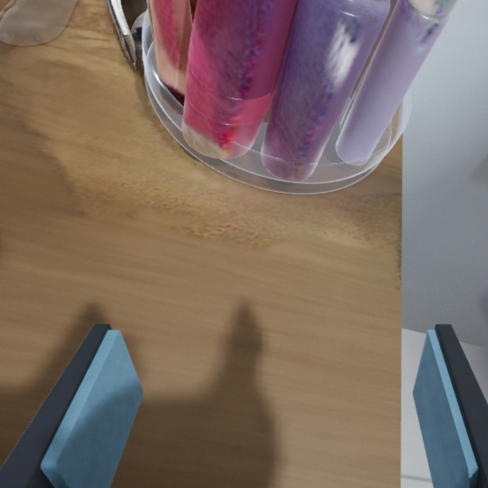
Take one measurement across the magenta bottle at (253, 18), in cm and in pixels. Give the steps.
Physical size ~ 5.2 cm
Edges: (196, 8), (292, 25)
Apparent size = sqrt((292 - 196)**2 + (25 - 8)**2) = 97 px
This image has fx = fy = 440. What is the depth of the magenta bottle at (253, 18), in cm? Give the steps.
Distance from the camera = focal length * physical size / apparent size = 440 * 5.2 / 97 = 23.6 cm
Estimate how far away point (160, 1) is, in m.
0.252
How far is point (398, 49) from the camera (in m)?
0.252
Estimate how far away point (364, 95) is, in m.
0.294
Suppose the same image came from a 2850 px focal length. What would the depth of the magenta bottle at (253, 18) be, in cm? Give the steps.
Distance from the camera = focal length * physical size / apparent size = 2850 * 5.2 / 97 = 152.8 cm
